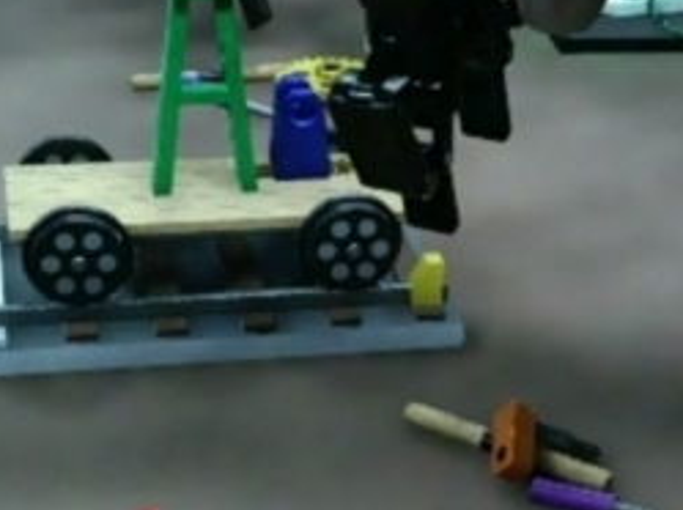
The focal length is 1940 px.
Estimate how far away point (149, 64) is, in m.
1.357
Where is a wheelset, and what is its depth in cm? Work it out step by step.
Pixel: (360, 256)
Edges: (313, 279), (386, 206)
Size in the image = sqrt((386 - 313)^2 + (279 - 206)^2) = 103 px
Real size ≈ 5.3 cm
Distance from the camera = focal length * real size / size in the image = 1940 * 5.3 / 103 = 99.8 cm
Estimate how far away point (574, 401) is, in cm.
95.4
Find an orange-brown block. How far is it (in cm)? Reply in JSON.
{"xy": [508, 431], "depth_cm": 87.4}
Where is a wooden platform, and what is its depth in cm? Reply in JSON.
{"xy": [198, 187], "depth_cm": 100.8}
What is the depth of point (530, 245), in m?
1.118
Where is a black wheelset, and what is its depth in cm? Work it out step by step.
Pixel: (67, 264)
Edges: (21, 256), (134, 256)
Size in the image = 134 - 21 = 113 px
Real size ≈ 5.4 cm
Distance from the camera = focal length * real size / size in the image = 1940 * 5.4 / 113 = 92.7 cm
